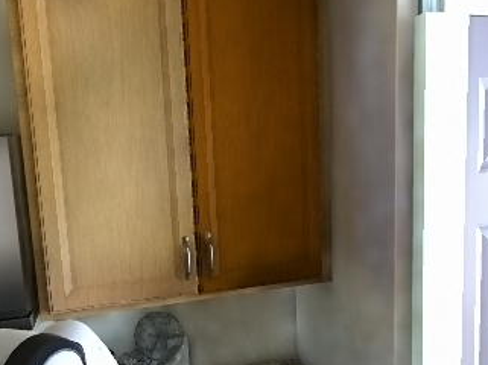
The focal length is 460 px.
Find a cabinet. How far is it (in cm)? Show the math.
Pixel: (131, 225)
Edges: (29, 121), (186, 105)
Span in the image = sqrt((186 - 29)**2 + (121 - 105)**2) = 158 px
True span ~ 35.0 cm
Depth = focal length * true span / span in the image = 460 * 35.0 / 158 = 101.9 cm
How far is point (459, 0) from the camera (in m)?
0.953
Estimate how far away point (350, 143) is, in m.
1.162
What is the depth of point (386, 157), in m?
1.004
